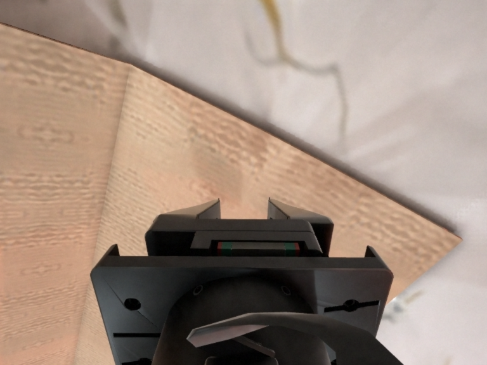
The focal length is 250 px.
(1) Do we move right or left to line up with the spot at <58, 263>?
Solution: left
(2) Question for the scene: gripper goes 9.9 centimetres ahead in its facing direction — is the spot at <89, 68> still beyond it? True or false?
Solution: false
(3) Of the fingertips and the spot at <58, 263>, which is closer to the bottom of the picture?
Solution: the spot at <58, 263>
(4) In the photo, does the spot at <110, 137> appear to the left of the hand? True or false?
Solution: true
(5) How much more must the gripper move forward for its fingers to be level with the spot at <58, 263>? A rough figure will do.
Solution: 7 centimetres
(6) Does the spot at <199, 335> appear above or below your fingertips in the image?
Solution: below
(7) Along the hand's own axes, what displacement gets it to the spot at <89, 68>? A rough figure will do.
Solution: 12 centimetres left, then 9 centimetres up, then 4 centimetres forward
